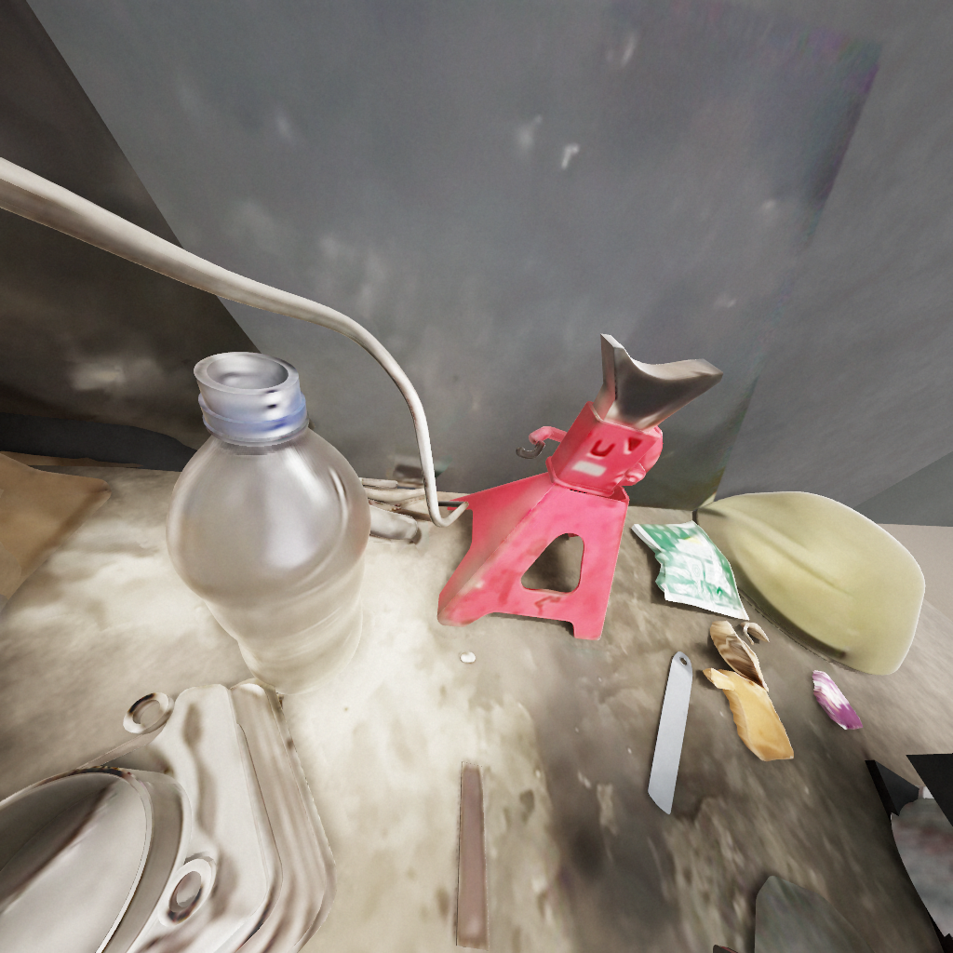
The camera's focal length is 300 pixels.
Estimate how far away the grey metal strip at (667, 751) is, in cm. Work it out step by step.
Real span ≈ 16.3 cm
Edges: (658, 806), (684, 654)
Span in the image = √((684 − 658)² + (806 − 654)²) = 154 px
Depth = focal length × real span ÷ span in the image = 300 × 16.3 ÷ 154 = 31.8 cm
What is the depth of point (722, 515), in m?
0.564
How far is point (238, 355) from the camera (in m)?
0.103
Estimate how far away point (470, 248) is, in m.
0.250
